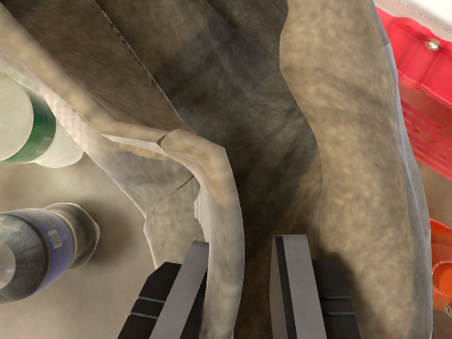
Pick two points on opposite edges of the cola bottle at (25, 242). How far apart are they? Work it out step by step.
Real size ≈ 8.7 cm
Edge pixels: (13, 210), (43, 288)
Apparent size = √((43 − 13)² + (288 − 210)²) = 84 px
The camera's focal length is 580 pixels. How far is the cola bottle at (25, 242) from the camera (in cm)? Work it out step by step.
Distance = focal length × real size ÷ apparent size = 580 × 8.7 ÷ 84 = 60.1 cm
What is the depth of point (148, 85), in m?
0.131
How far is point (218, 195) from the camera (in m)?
0.088
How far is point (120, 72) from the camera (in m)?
0.129
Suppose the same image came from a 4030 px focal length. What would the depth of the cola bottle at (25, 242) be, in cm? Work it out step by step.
Distance = focal length × real size ÷ apparent size = 4030 × 8.7 ÷ 84 = 417.4 cm
